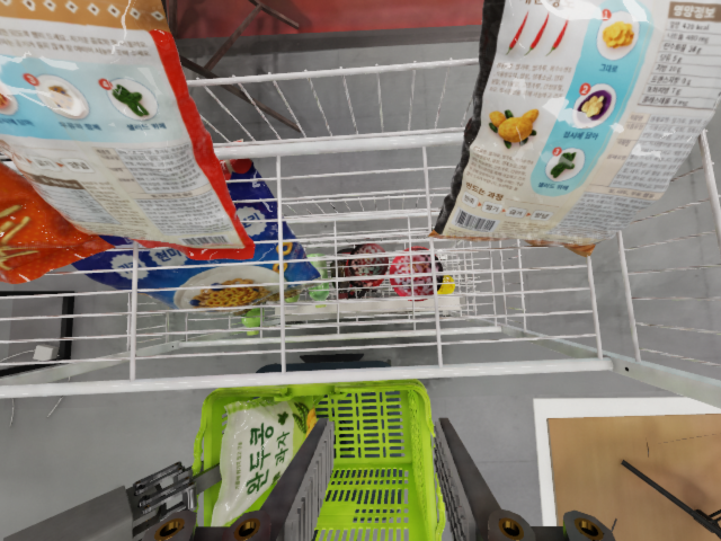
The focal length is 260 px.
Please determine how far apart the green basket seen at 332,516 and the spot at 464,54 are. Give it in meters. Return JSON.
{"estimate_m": 1.756}
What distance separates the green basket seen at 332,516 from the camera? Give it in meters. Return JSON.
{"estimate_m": 0.438}
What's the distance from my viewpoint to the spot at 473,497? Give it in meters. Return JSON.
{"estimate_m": 0.078}
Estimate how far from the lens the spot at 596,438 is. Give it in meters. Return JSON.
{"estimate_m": 0.972}
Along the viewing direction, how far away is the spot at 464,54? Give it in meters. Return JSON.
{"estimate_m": 1.199}
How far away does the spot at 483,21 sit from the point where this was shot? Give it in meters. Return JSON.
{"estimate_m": 0.140}
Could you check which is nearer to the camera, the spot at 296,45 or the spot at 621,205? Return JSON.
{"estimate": "spot at 621,205"}
